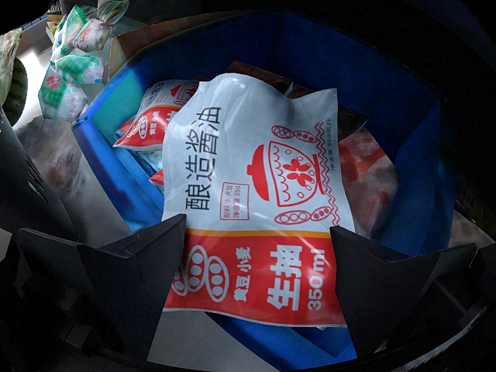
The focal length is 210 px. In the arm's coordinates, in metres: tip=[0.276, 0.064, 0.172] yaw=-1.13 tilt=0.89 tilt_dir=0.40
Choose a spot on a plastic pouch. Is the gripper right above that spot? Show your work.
Plastic pouch: at (95, 28)
Going straight down, the gripper lands at: (238, 260)
Offset right in the image ≈ -0.207 m
Offset up in the image ≈ 0.215 m
Image right, in the arm's axes = (cos(yaw), sin(yaw)) = (cos(-1.13), sin(-1.13)) = (0.427, -0.904)
Image up, in the arm's axes = (-sin(yaw), cos(yaw)) = (0.904, 0.427)
Move = offset right × image right + offset up × image up = -0.207 × (0.427, -0.904) + 0.215 × (0.904, 0.427) = (0.106, 0.279) m
Goal = tip + move = (0.276, 0.064) + (0.106, 0.279) = (0.382, 0.343) m
Length of the move = √(0.106² + 0.279²) = 0.298 m
Lined up (within 0.02 m)? 0.298 ≥ 0.02, so no
